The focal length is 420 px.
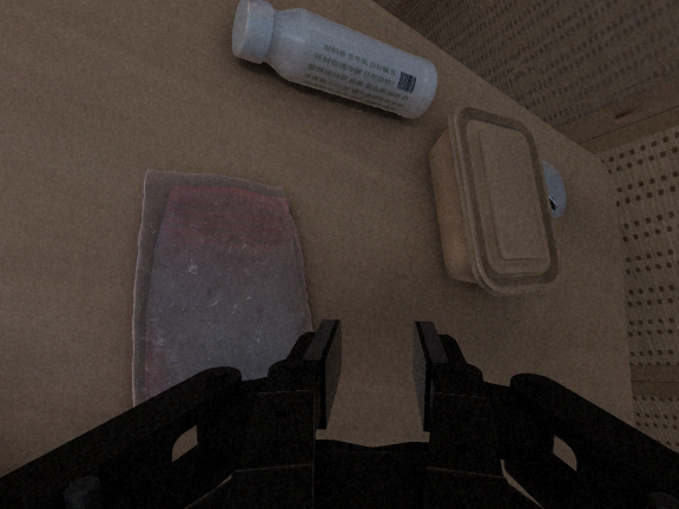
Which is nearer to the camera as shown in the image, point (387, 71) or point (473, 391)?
point (473, 391)

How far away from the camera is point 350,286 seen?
336mm

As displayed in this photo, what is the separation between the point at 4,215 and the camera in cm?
24.0

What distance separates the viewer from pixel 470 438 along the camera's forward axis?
0.240 feet

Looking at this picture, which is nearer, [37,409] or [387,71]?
[37,409]

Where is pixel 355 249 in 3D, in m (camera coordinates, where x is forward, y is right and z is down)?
(0.345, 0.015, -0.005)

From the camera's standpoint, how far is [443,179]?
38.1 centimetres

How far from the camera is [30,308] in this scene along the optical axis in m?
0.24

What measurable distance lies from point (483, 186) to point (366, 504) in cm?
32.7

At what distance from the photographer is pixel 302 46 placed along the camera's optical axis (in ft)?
1.00

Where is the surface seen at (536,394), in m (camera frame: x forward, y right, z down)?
(0.096, 0.048, 0.033)

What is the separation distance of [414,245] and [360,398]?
0.467 ft

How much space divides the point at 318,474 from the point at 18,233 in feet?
0.79

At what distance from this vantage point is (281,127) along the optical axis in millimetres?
335

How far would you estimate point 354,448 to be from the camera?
8.3cm

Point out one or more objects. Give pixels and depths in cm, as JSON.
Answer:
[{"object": "white bottle", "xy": [342, 70], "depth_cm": 32.3}]

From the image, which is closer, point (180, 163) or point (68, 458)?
point (68, 458)

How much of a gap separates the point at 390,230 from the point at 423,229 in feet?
0.13
